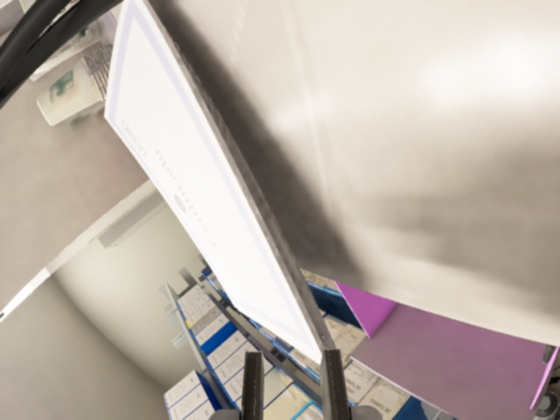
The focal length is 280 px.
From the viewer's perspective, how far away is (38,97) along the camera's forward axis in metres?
0.247

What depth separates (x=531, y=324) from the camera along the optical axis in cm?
8.3

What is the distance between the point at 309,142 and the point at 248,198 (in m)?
0.042

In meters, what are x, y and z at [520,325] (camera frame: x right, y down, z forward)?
(0.115, 0.055, 0.089)

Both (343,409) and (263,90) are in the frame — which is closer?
(343,409)

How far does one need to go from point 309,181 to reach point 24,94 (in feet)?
1.485

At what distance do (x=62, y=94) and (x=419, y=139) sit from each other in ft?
1.293

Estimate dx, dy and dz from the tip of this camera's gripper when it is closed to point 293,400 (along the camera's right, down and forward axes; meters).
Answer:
(0.043, 0.612, 0.716)

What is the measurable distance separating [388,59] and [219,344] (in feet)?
5.402

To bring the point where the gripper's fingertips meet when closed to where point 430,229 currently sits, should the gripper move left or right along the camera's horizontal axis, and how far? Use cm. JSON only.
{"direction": "right", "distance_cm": 6.0}

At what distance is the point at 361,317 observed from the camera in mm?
557

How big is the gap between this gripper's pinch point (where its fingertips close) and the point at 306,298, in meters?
0.062

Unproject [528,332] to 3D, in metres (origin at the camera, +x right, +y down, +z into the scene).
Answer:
(0.121, 0.060, 0.086)

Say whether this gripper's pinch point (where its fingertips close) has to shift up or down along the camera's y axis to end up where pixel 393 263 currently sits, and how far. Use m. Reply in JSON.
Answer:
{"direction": "up", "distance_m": 0.036}

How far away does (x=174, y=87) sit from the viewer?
14.8 cm

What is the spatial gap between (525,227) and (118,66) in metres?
0.289

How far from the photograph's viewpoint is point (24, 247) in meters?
0.281

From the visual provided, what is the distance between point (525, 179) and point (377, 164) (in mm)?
60

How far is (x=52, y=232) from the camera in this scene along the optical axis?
30.6 centimetres

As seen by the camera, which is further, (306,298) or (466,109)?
(306,298)

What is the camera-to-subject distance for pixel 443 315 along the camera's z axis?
0.136 m

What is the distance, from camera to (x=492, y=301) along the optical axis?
0.098 meters

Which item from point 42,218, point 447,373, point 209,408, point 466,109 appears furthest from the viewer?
point 209,408

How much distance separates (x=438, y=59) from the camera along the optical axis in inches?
2.44

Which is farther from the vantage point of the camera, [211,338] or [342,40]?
[211,338]

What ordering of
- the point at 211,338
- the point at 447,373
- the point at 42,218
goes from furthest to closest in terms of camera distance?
the point at 211,338 → the point at 447,373 → the point at 42,218

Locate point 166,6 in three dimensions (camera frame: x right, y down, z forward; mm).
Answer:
(-76, -136, 140)
